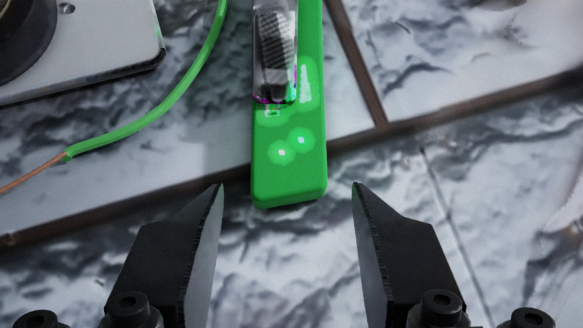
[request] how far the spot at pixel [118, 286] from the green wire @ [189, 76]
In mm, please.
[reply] 114 millimetres
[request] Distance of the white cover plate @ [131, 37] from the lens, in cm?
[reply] 20.8 centimetres
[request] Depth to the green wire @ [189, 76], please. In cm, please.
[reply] 20.3 centimetres
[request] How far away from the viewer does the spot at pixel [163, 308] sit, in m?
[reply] 0.098 metres
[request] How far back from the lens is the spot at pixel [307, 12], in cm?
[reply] 20.4 centimetres
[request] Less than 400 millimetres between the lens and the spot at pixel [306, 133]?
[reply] Yes
